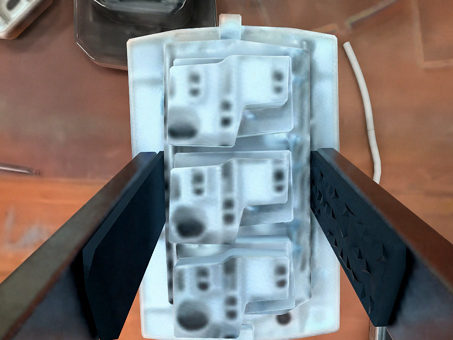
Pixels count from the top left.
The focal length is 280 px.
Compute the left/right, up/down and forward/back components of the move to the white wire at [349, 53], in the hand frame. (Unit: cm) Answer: 6.1 to the right / 4.0 up / 7.2 forward
